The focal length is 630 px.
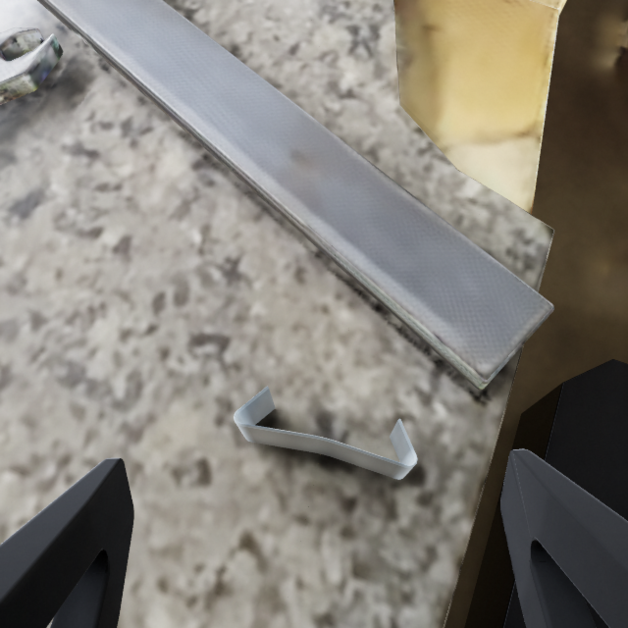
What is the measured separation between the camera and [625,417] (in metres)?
0.905

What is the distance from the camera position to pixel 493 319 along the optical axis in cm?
18.3

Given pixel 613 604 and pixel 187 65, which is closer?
pixel 613 604

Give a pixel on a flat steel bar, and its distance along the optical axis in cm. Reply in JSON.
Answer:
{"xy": [459, 327], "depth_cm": 18.2}

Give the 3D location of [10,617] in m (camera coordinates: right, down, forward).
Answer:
(-0.033, 0.033, 0.069)

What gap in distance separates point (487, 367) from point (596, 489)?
0.802 meters

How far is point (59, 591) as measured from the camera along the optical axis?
8.1cm

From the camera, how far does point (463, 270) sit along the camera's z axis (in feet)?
0.619

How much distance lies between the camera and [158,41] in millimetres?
222

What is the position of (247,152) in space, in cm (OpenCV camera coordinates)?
(-2.1, -5.2, 20.5)

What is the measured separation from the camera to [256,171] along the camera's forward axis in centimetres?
20.2

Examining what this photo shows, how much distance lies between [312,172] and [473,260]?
0.189ft

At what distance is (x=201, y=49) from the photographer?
221 mm

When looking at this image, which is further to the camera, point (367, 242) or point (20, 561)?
point (367, 242)

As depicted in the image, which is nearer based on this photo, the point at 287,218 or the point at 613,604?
the point at 613,604

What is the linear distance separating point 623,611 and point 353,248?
13.3cm

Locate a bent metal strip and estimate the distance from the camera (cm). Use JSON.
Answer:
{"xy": [258, 433], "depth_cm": 16.4}

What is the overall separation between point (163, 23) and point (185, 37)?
0.011 m

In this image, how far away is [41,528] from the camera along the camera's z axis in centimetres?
8.3
